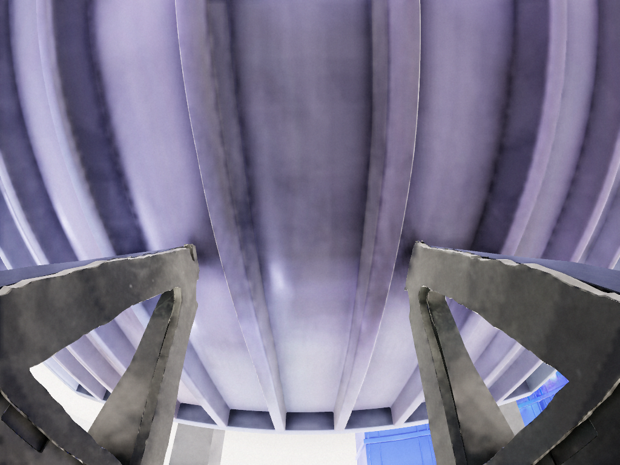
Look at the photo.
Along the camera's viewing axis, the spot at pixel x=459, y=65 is 51 mm out.
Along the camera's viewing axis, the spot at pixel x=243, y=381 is 131 mm out.
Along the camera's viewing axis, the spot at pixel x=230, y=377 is 128 mm out.
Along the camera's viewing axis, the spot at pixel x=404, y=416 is 132 mm out.
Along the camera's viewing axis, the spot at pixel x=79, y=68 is 43 mm out.
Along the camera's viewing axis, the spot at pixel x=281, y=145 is 63 mm out.
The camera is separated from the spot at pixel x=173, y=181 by 68 mm.
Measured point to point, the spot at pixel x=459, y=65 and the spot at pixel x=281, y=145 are 47 mm apart.
